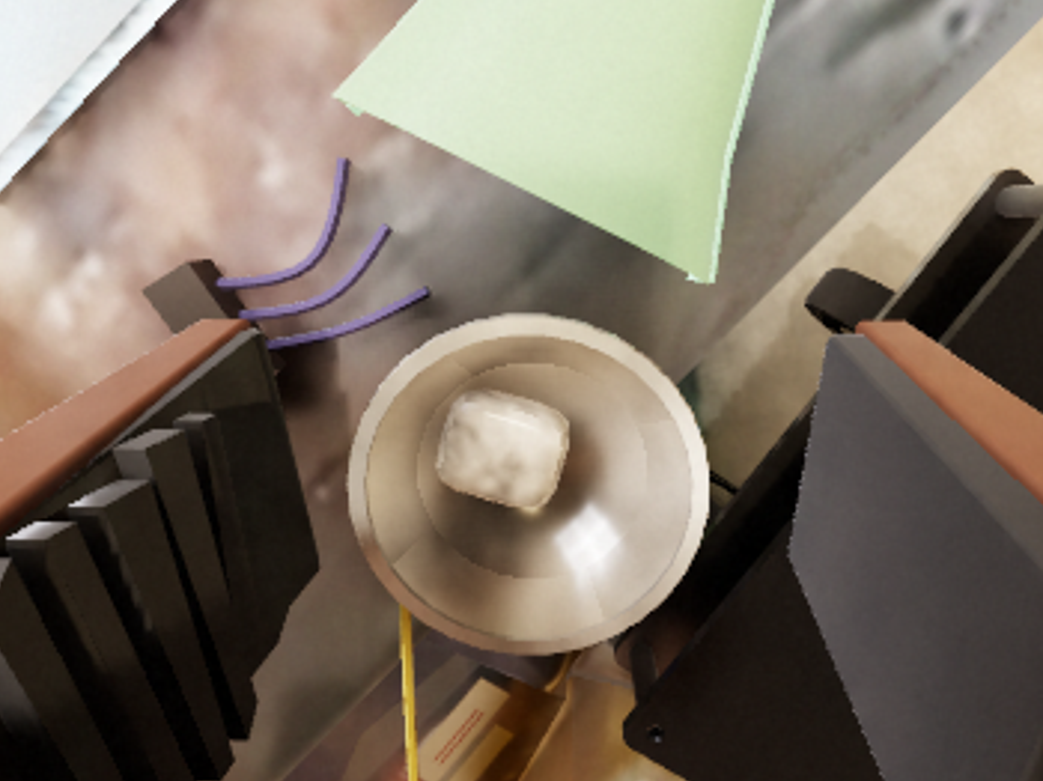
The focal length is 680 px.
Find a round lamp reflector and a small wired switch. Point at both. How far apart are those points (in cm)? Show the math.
Round lamp reflector: pixel (517, 463), depth ≈ 7.3 cm
Small wired switch: pixel (195, 296), depth ≈ 7.1 cm
Gap in the image plane ≈ 3.8 cm
Depth gap = 7.3 - 7.1 = 0.2 cm
Total distance = √(gap in the image plane² + depth gap²) = √(3.8² + 0.2²) = 3.8 cm
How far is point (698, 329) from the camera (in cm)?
7.9
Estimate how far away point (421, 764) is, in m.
0.78
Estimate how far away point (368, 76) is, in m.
0.06
